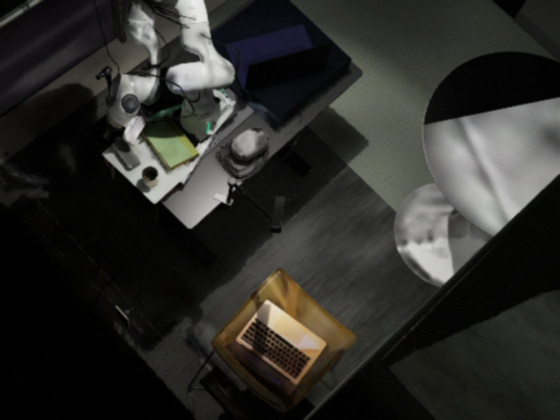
[request] Please determine how far apart the yellow chair at pixel (293, 299) and the laptop at pixel (264, 68) are. (in centimetres) No need to be exact.
[reply] around 94cm
[request] In this picture, how far from the camera is the green book at pixel (173, 150)? (in centimetres) No need to be exact.
[reply] around 327cm
[request] Estimate the camera's range to the surface at (79, 211). (in centimetres) No need to be exact.
[reply] around 420cm
[request] Give me the depth of the laptop at pixel (264, 68). (in centimetres) No need to be exact.
[reply] around 322cm
